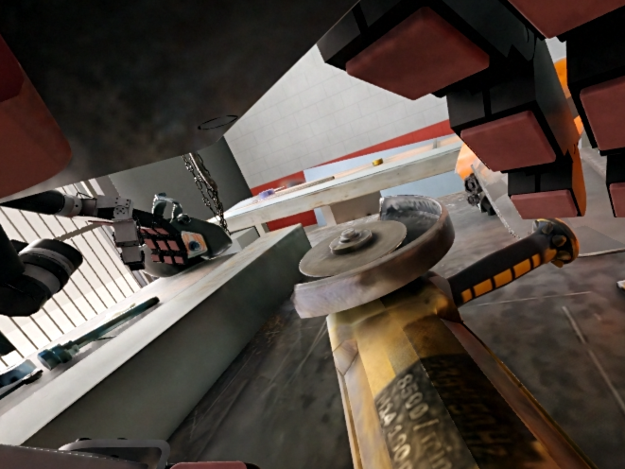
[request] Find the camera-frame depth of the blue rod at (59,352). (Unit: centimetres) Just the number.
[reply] 71.8
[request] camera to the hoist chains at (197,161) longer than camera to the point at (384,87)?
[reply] Yes
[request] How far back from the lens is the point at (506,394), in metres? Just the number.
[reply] 0.112
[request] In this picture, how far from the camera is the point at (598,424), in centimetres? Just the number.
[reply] 14.0
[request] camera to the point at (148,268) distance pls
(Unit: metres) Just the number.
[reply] 1.154
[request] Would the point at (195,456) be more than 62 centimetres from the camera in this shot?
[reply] No
